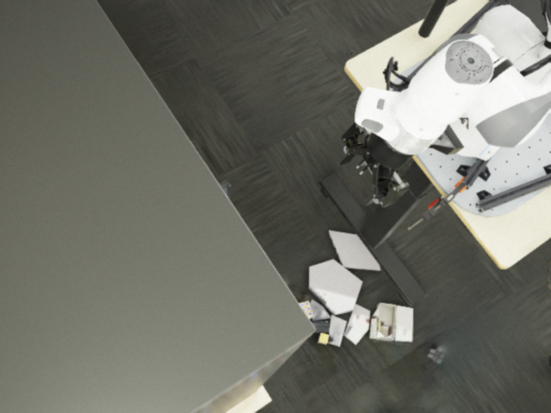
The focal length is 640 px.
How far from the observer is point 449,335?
2.396m

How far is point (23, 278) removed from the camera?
0.671 meters

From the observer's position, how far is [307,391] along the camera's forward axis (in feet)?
7.438

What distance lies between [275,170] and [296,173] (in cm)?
8.3

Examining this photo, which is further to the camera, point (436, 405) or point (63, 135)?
point (436, 405)

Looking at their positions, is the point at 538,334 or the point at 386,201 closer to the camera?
the point at 386,201

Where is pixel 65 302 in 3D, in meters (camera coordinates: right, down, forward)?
(-0.219, 0.100, 0.667)

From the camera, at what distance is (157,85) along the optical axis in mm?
2634

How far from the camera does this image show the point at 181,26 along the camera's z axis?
2749 millimetres

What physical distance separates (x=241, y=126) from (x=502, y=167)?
1.221 metres

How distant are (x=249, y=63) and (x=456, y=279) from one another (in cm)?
122.8

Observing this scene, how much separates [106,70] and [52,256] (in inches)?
9.31

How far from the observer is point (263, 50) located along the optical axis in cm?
275.2

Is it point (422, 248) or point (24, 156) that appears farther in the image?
point (422, 248)

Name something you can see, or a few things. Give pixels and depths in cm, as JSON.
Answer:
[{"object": "white paper", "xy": [359, 317], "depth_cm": 237.6}, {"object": "open carton", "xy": [387, 329], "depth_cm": 237.4}]

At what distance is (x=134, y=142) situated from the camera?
740mm

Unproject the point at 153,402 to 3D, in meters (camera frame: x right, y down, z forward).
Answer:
(-0.122, 0.196, 0.642)

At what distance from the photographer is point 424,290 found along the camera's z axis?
8.034 ft
